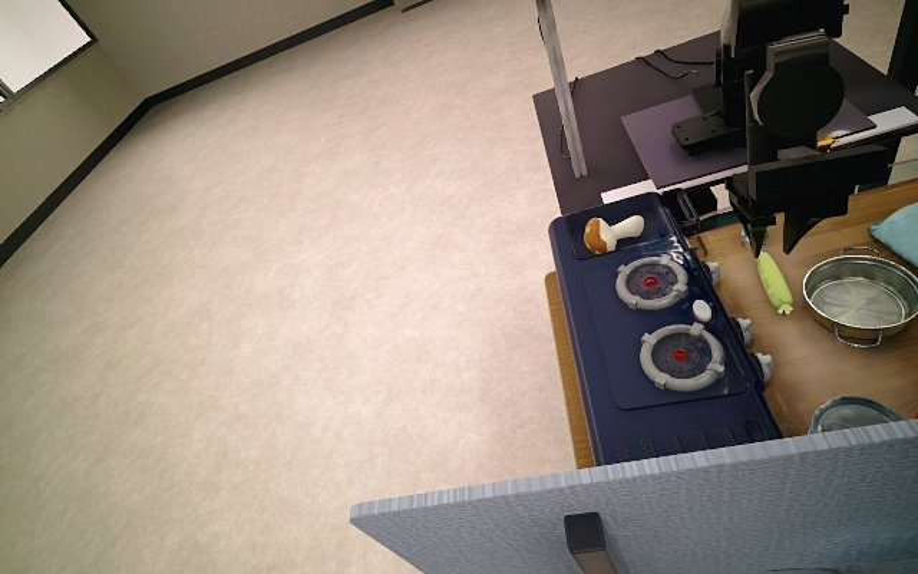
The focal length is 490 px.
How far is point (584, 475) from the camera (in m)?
0.270
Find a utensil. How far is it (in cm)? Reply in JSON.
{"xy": [779, 289], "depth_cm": 56.3}
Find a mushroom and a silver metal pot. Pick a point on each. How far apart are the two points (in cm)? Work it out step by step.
Mushroom: at (600, 241), depth ~ 66.8 cm
Silver metal pot: at (844, 294), depth ~ 54.9 cm
Offset in the image plane ~ 24.7 cm
Depth offset = 66.8 - 54.9 = 11.9 cm
Distance = sqrt(offset in the image plane**2 + depth offset**2) = sqrt(24.7**2 + 11.9**2) = 27.4 cm
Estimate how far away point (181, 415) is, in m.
1.855
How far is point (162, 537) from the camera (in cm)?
150.8
